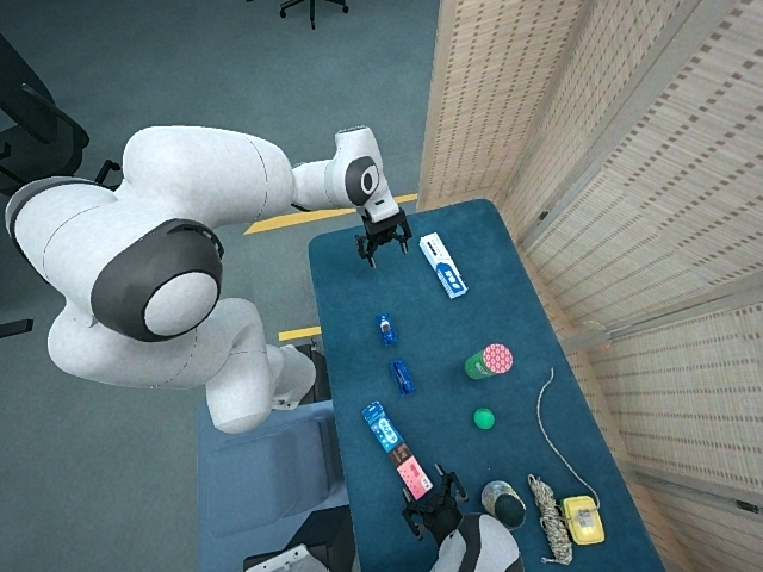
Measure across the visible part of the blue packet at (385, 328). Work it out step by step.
True span: about 9.4 cm
Opposite edges: (381, 314), (391, 344)
Apparent span = sqrt((391 - 381)^2 + (344 - 314)^2) = 32 px
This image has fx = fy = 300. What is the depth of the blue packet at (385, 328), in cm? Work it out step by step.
Distance from the camera = focal length * true span / apparent span = 300 * 9.4 / 32 = 88.1 cm
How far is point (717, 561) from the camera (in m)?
0.89
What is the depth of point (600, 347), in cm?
122.4
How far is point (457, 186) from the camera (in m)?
1.39
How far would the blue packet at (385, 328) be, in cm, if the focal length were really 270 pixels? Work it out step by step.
Distance from the camera = focal length * true span / apparent span = 270 * 9.4 / 32 = 79.3 cm
